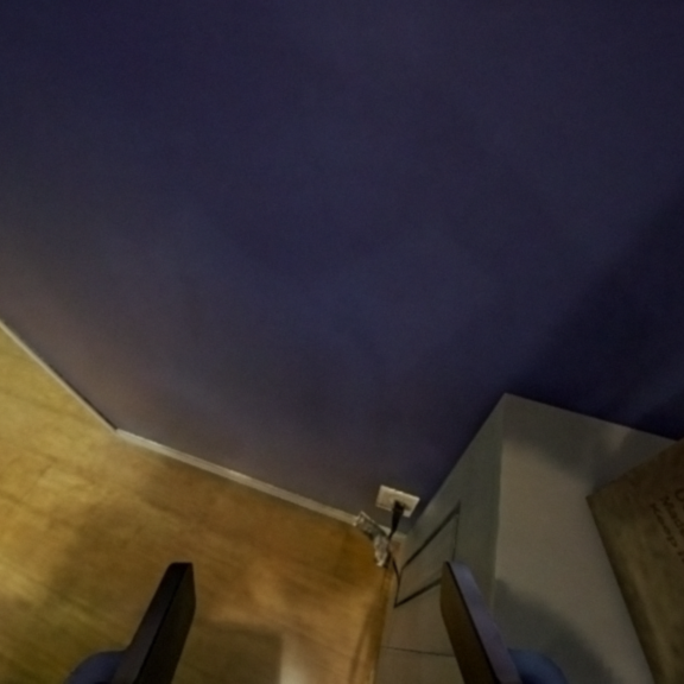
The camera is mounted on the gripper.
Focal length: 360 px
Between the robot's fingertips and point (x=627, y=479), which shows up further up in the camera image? In the camera image, point (x=627, y=479) appears further up.
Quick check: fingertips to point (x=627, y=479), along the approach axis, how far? It's 4.8 inches.
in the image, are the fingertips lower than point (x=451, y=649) No.
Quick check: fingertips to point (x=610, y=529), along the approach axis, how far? It's 5.1 inches.
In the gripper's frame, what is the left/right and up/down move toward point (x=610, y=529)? The in-plane displacement from the gripper axis to point (x=610, y=529) amounts to 9.1 inches to the right and 3.9 inches down.
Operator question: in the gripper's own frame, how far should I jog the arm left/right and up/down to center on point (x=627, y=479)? The sideways and vertical offset from the gripper's axis to point (x=627, y=479) is 9.0 inches to the right and 1.9 inches down.
